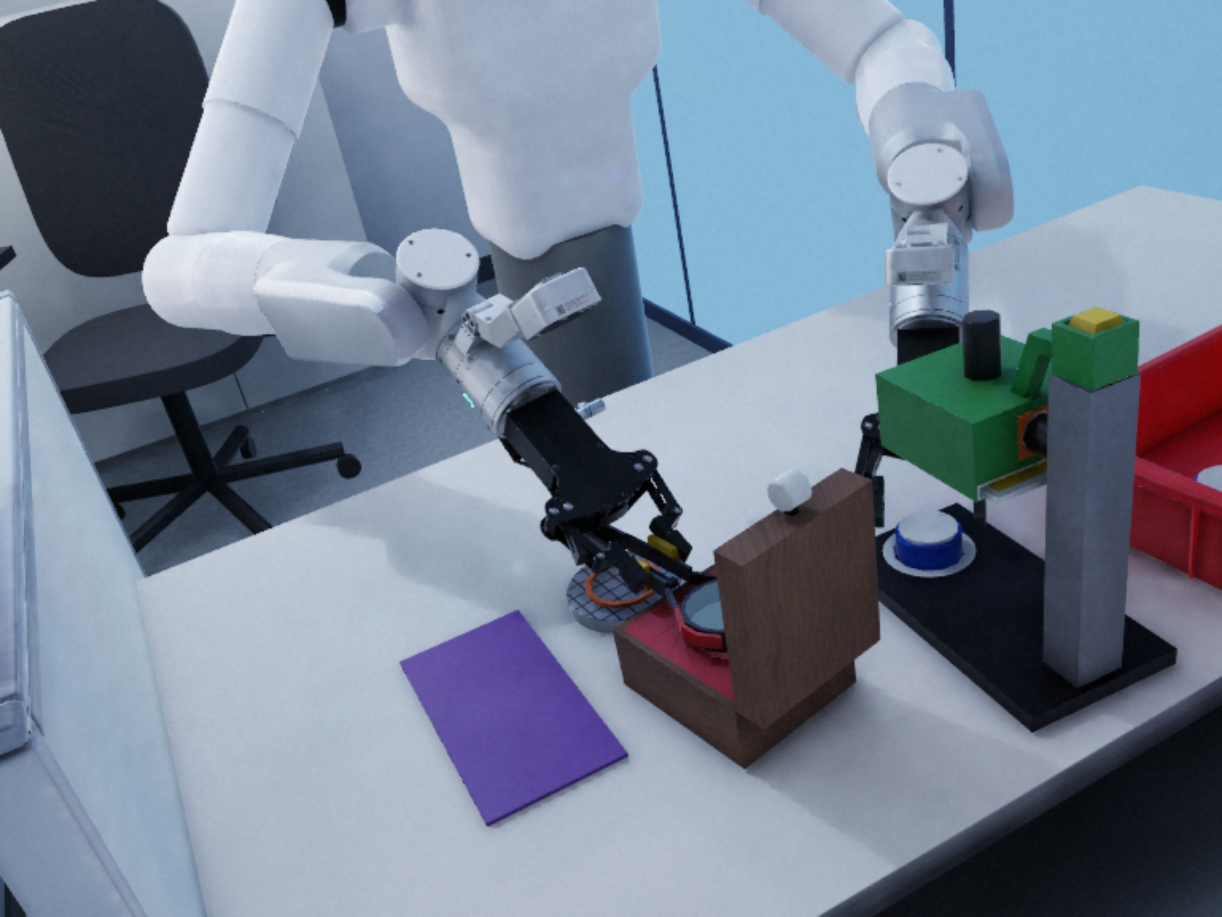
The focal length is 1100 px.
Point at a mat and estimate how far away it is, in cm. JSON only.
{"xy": [511, 718], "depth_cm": 71.2}
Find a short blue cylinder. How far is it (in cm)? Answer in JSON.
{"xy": [917, 530], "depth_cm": 75.5}
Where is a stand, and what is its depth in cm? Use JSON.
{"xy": [1054, 655], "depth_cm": 64.2}
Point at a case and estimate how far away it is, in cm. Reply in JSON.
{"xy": [788, 655], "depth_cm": 59.5}
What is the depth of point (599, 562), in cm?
70.6
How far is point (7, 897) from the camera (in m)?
1.61
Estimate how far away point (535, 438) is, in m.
0.74
